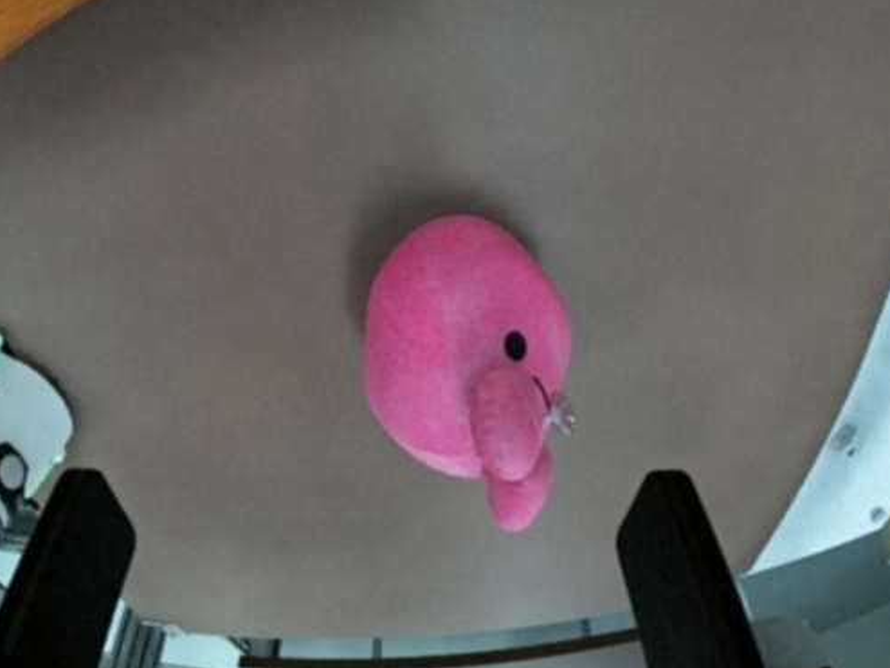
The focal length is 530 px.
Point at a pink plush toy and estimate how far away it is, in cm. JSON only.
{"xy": [490, 328], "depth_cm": 32.1}
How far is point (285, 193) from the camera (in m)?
0.388
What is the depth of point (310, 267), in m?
0.427
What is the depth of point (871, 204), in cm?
36.4
